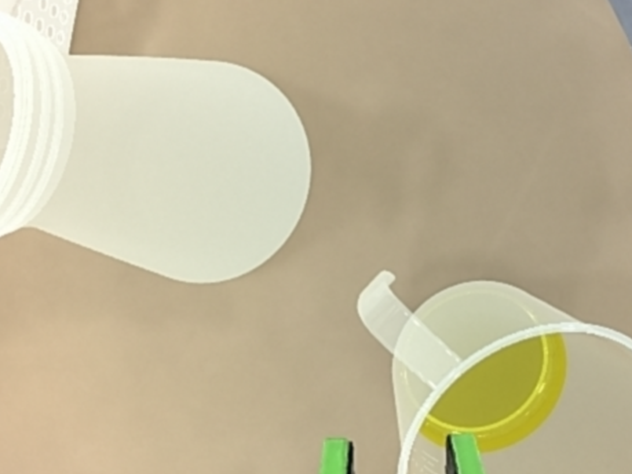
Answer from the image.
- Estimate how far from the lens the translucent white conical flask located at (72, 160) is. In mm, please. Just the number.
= 94
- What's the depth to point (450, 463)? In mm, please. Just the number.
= 132
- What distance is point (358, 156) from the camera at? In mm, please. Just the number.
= 238
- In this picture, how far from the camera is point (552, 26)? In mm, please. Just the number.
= 224
